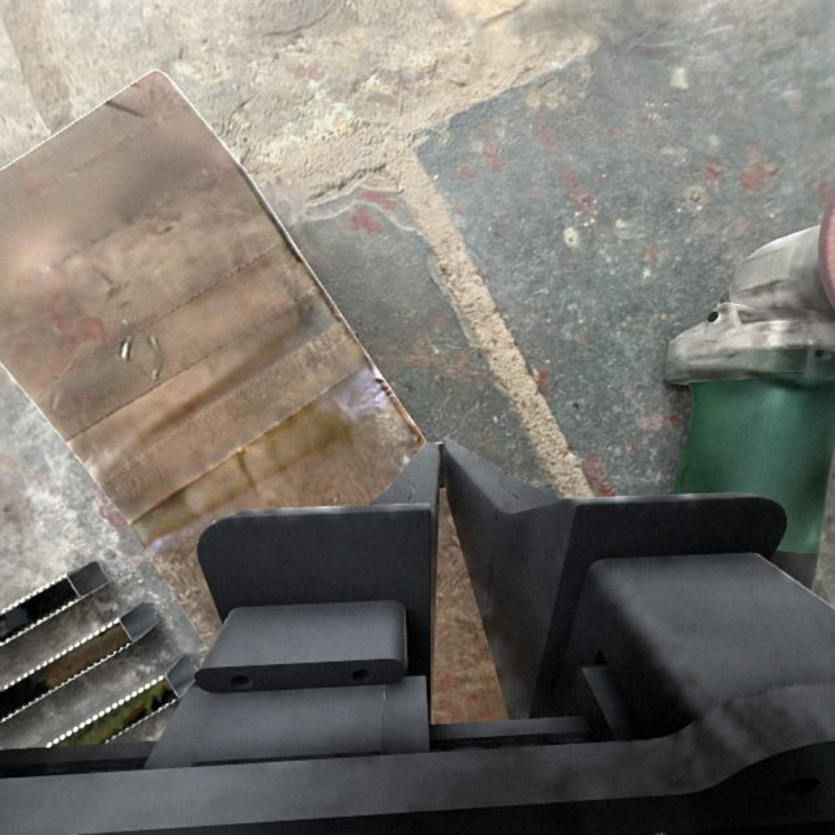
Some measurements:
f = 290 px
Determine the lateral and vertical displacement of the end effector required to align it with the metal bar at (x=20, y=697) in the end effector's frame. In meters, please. left: 0.290, down: 0.208
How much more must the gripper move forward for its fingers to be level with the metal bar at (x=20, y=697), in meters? 0.035
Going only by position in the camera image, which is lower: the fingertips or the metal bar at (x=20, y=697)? the metal bar at (x=20, y=697)
